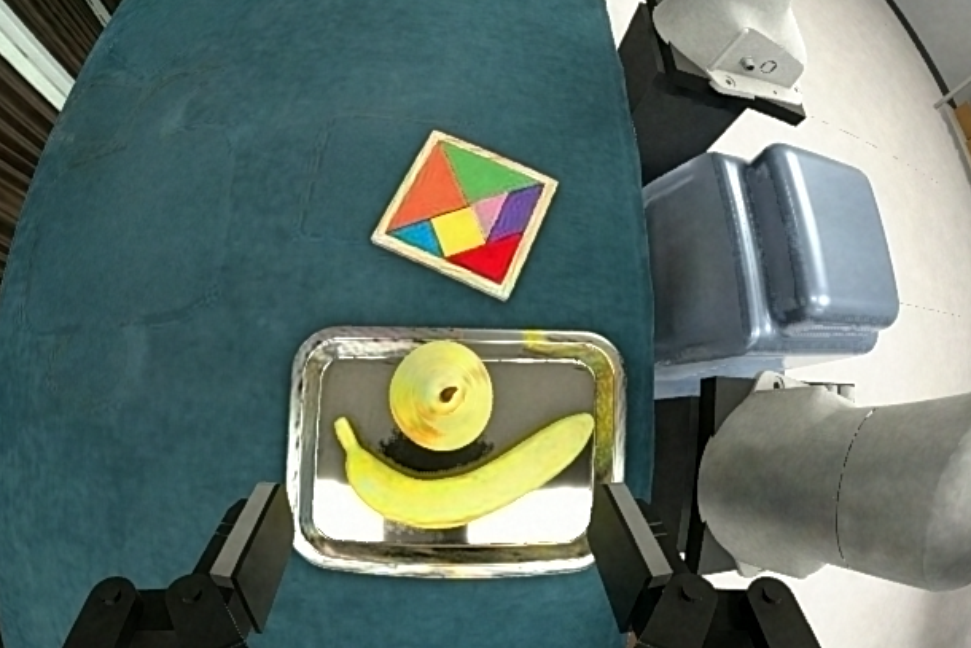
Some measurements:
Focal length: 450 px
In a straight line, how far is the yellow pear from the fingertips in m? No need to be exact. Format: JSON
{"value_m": 0.11}

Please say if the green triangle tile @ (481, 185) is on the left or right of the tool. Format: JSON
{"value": "right"}

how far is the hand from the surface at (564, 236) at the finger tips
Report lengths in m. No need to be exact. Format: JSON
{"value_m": 0.29}

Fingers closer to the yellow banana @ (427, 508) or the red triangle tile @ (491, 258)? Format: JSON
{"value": "yellow banana"}

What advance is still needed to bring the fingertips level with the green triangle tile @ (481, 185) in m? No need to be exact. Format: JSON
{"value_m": 0.28}

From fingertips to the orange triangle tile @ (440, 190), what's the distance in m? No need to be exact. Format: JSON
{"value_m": 0.29}

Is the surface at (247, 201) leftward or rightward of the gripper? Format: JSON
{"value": "left"}

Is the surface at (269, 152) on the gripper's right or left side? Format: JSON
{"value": "left"}

